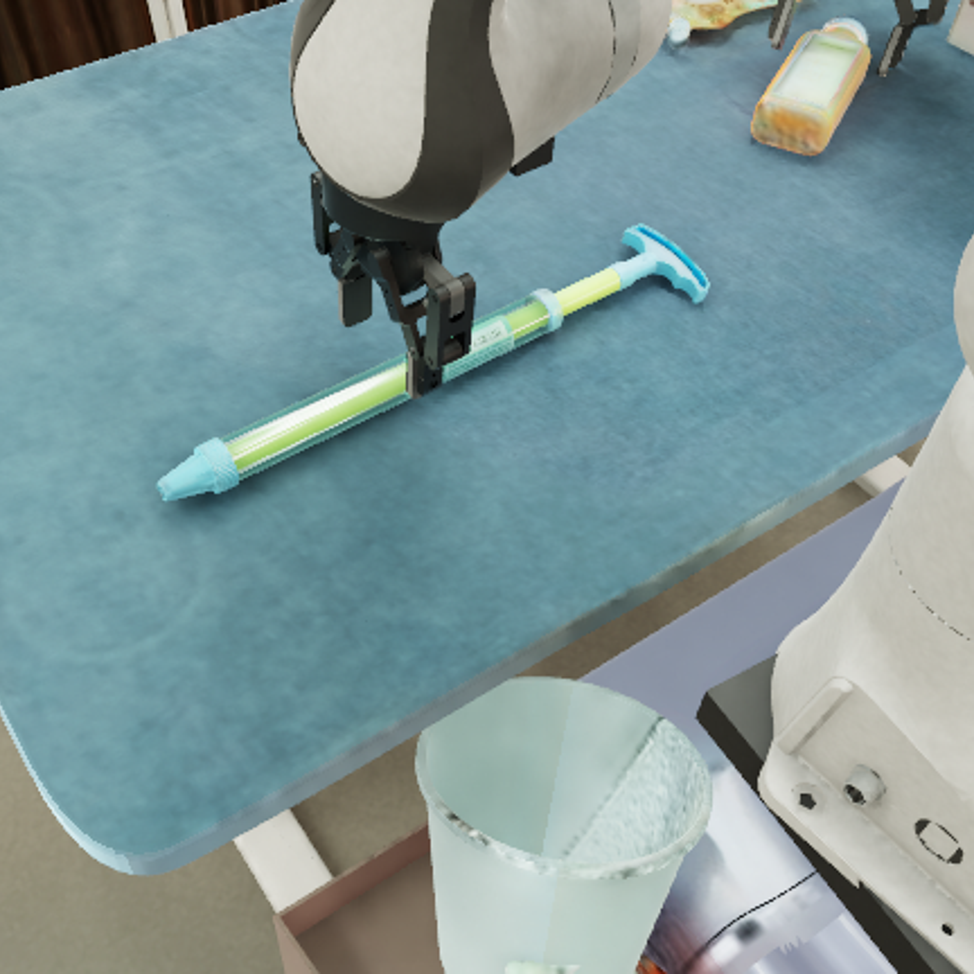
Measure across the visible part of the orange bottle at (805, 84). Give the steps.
Real span ≈ 6.2 cm
Endpoints: (779, 70), (847, 107)
Apparent span = √((847 - 779)² + (107 - 70)²) = 77 px
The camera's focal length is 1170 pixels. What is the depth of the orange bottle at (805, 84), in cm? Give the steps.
Depth = focal length · real span / apparent span = 1170 · 6.2 / 77 = 94.2 cm
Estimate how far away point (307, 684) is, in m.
0.633
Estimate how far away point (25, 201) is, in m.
0.907
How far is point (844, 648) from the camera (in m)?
0.523
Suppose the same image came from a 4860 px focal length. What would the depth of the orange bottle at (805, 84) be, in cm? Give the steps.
Depth = focal length · real span / apparent span = 4860 · 6.2 / 77 = 391.3 cm
